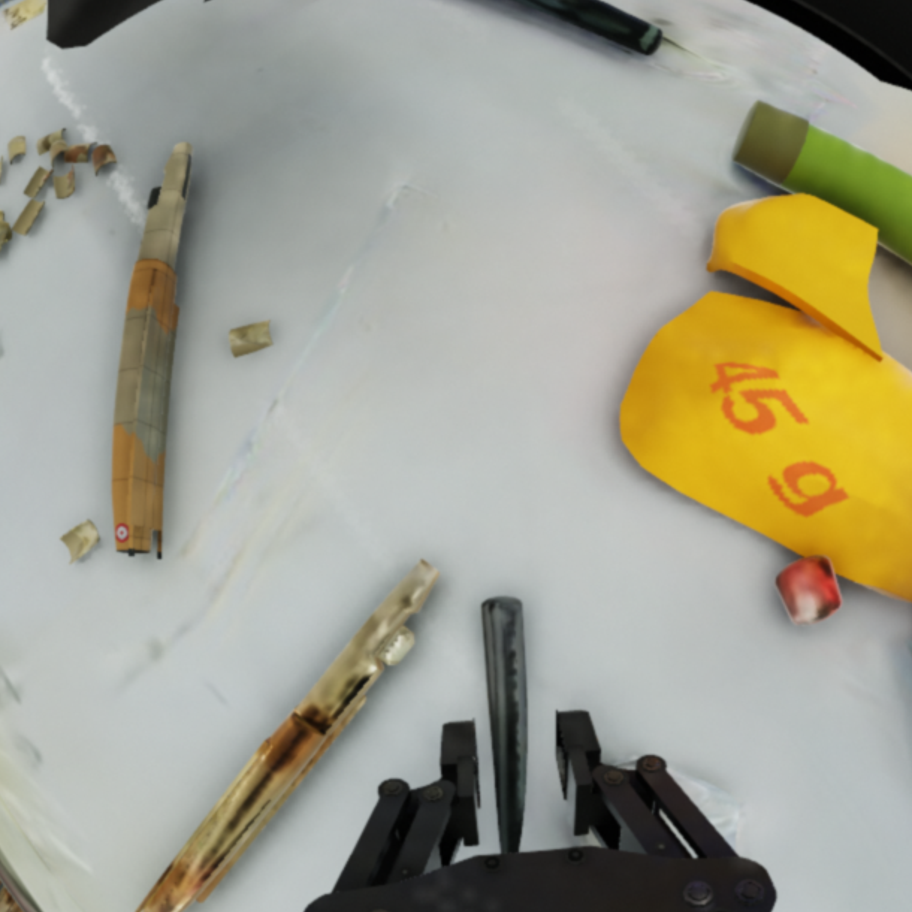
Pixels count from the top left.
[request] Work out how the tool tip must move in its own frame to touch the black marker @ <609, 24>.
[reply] 50 mm right, 238 mm up and 139 mm forward
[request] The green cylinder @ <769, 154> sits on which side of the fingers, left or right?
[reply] right
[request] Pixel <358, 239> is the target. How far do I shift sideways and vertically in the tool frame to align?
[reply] 50 mm left and 134 mm up
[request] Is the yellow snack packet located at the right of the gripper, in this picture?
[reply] yes
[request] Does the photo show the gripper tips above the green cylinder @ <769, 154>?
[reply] no
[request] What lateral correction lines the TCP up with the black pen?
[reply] 3 mm left
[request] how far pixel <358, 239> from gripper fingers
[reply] approximately 176 mm
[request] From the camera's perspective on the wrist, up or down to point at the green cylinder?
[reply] up
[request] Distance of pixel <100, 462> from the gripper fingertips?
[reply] approximately 175 mm
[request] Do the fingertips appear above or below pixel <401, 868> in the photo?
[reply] above
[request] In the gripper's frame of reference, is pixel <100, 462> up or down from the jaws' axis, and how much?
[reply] 62 mm up
